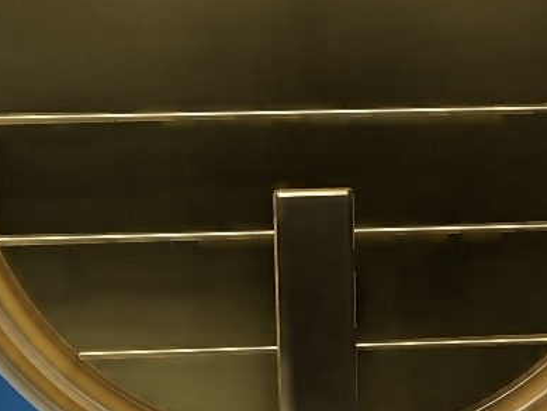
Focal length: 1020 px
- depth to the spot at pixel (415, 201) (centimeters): 8
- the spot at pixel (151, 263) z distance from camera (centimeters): 8
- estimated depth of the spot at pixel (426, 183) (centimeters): 8
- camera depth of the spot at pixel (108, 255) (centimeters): 8
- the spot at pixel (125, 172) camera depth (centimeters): 8
